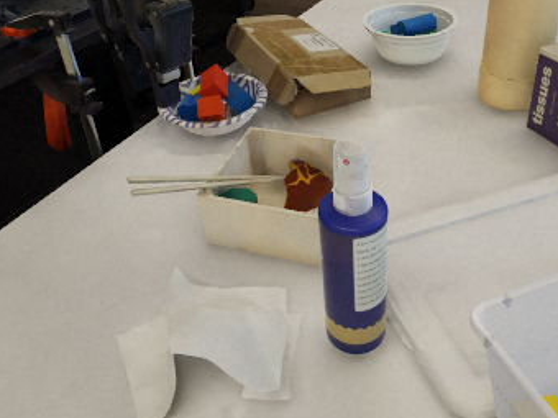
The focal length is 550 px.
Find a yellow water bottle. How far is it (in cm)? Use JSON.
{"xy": [539, 15], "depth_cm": 67.3}
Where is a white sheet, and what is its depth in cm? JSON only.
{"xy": [245, 323], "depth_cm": 44.0}
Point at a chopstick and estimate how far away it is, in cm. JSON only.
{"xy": [137, 192], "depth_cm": 48.3}
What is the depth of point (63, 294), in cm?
52.4
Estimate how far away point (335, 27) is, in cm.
105.3
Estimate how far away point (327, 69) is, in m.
0.77
